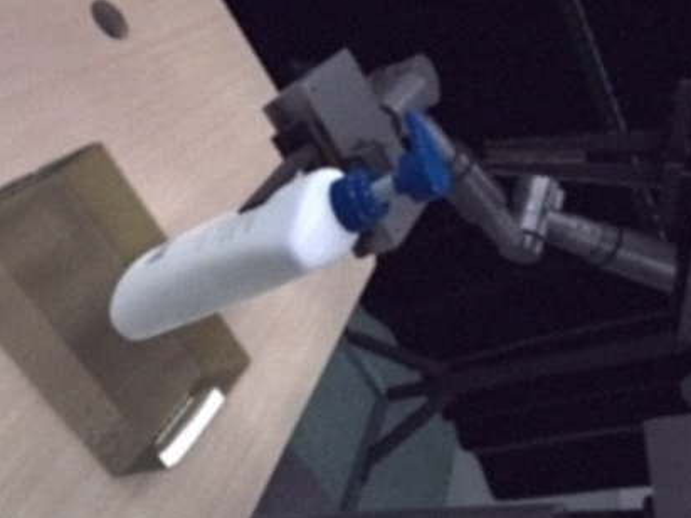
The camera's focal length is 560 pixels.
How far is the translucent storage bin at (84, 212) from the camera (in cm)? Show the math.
True size: about 25.4 cm
Edge pixels: (1, 185), (204, 428)
Size in pixels = sqrt((204 - 1)^2 + (428 - 185)^2) = 317 px
Depth = focal length * true size / size in pixels = 560 * 25.4 / 317 = 44.9 cm
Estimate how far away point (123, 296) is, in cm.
42.4
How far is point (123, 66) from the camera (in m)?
0.65
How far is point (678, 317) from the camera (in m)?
0.23
